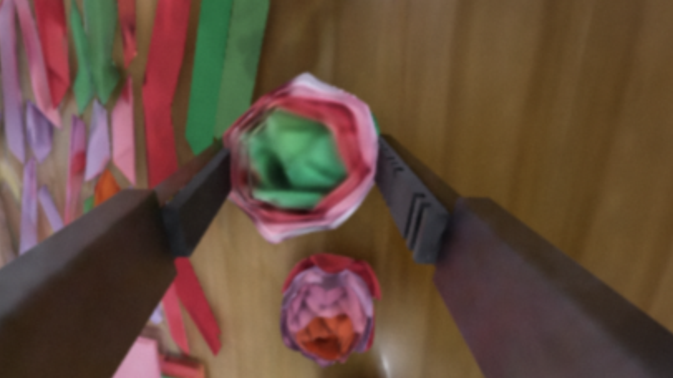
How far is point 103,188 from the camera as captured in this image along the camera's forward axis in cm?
14.8

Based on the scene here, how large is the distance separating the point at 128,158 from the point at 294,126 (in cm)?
13.6

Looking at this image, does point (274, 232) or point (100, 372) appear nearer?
point (100, 372)

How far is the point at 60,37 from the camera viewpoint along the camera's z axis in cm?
12.8

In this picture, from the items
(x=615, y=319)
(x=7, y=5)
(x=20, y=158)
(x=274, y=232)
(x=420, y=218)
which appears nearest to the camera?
(x=615, y=319)

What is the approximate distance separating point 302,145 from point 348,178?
17 millimetres

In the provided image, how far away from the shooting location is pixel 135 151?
0.142m

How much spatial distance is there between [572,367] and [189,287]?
7.25 inches

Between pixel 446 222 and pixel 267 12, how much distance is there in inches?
4.99

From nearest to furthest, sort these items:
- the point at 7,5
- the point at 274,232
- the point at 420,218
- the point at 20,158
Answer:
the point at 420,218 < the point at 274,232 < the point at 7,5 < the point at 20,158

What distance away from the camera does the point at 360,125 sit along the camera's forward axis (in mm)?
79

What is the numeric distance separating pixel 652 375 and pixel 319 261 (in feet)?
0.379

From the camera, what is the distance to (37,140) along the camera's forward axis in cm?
14.3

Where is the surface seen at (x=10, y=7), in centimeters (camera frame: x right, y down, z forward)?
(-18.6, -10.4, 12.4)

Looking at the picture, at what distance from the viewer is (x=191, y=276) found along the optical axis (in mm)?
159

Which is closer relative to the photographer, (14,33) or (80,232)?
(80,232)

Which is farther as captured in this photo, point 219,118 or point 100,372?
point 219,118

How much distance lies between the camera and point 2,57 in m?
0.131

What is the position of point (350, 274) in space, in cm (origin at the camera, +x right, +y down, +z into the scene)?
(0.6, 4.4, 13.6)

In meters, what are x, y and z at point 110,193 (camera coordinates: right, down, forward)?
(-0.144, 0.003, 0.149)

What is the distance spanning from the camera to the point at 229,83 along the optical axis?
0.128 meters

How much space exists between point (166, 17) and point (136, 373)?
23.2cm

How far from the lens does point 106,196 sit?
149 mm
